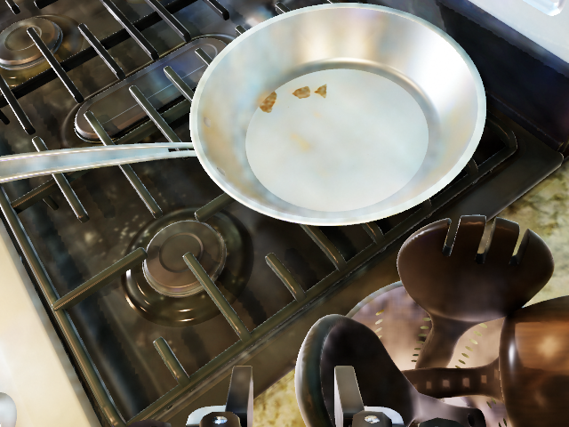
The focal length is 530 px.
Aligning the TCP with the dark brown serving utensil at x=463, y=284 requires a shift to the right.
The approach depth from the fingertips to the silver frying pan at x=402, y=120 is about 34.4 centimetres.
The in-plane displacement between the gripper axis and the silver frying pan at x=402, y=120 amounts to 11.4 centimetres to the right and 11.6 centimetres up.
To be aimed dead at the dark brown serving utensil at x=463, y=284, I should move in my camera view up.
